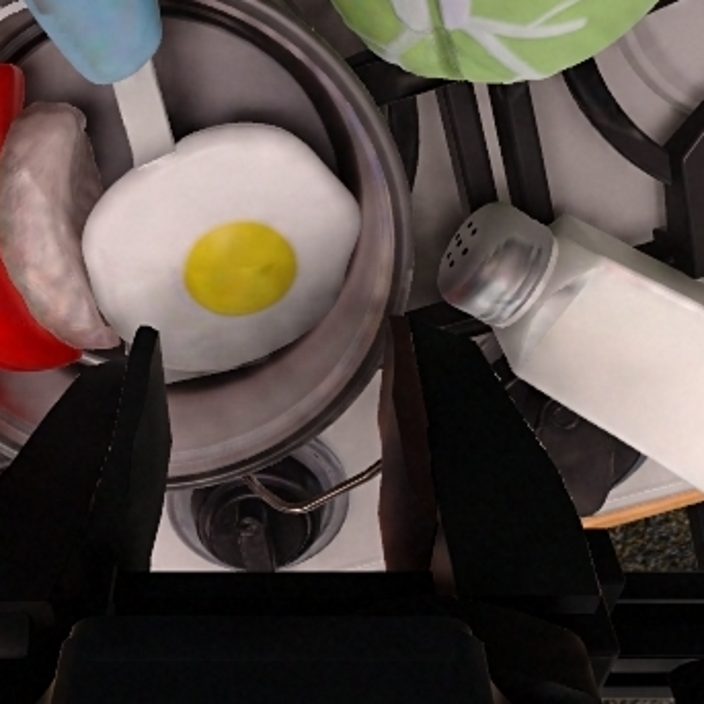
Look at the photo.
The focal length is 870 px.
In the left-right direction, the white shaker bottle at column 702, row 415 is displaced from the claw by 8.5cm to the right.
Distance from the claw tips to the white fried egg is estimated at 4.4cm.
With respect to the gripper tips, the lateral displacement of the surface at column 341, row 101 is 1.1cm to the right.
The white shaker bottle at column 702, row 415 lies ahead of the gripper tips, along the gripper axis, by 2.9cm.
The approach depth from the fingertips to the surface at column 341, row 101 is about 4.1cm.
